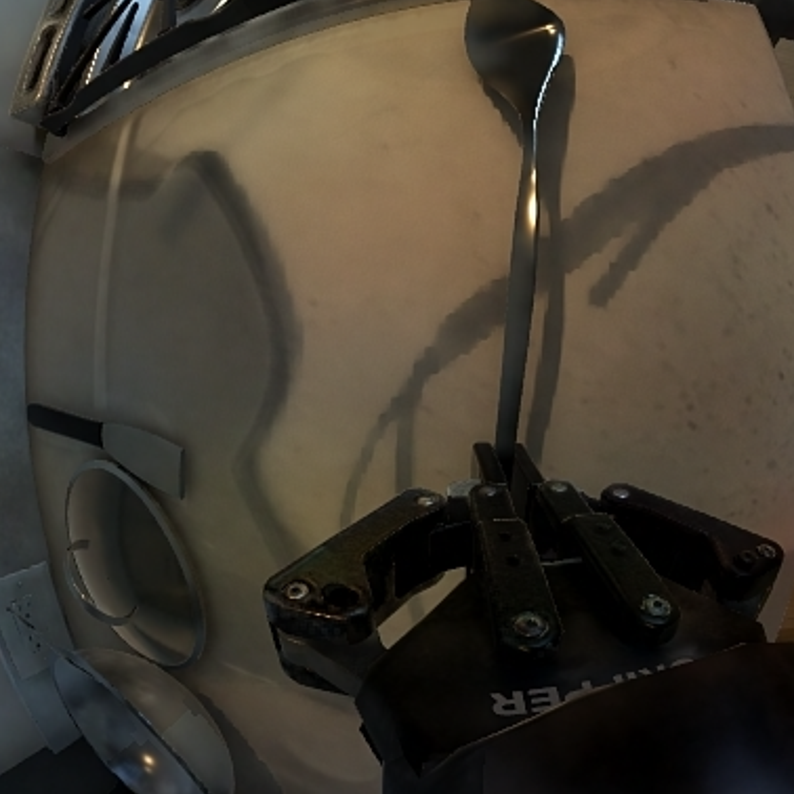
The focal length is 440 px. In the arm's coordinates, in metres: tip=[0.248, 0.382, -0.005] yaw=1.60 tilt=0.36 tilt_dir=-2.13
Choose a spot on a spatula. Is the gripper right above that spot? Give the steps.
Spatula: pixel (139, 456)
Where the gripper would land: (502, 450)
Offset right in the picture ≈ -0.236 m
Offset up in the picture ≈ -0.025 m
Picture right, in the arm's axes = (cos(yaw), sin(yaw)) = (cos(1.60), sin(1.60)) = (-0.029, 1.000)
Picture up, in the arm's axes = (-sin(yaw), cos(yaw)) = (-1.000, -0.029)
Move = offset right × picture right + offset up × picture up = -0.236 × (-0.029, 1.000) + (-0.025) × (-1.000, -0.029) = (0.032, -0.235) m
Target = tip + move = (0.248, 0.382) + (0.032, -0.235) = (0.280, 0.147) m
Length of the move = √(0.032² + (-0.235)²) = 0.237 m
Lined up (within 0.02 m)? 0.237 ≥ 0.02, so no
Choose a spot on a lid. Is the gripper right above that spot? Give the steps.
Lid: pixel (124, 555)
Where the gripper would land: (502, 450)
Offset right in the picture ≈ -0.254 m
Offset up in the picture ≈ -0.100 m
Picture right, in the arm's axes = (cos(yaw), sin(yaw)) = (cos(1.60), sin(1.60)) = (-0.029, 1.000)
Picture up, in the arm's axes = (-sin(yaw), cos(yaw)) = (-1.000, -0.029)
Move = offset right × picture right + offset up × picture up = -0.254 × (-0.029, 1.000) + (-0.100) × (-1.000, -0.029) = (0.107, -0.251) m
Target = tip + move = (0.248, 0.382) + (0.107, -0.251) = (0.355, 0.131) m
Length of the move = √(0.107² + (-0.251)²) = 0.273 m
Lined up (within 0.02 m)? 0.273 ≥ 0.02, so no
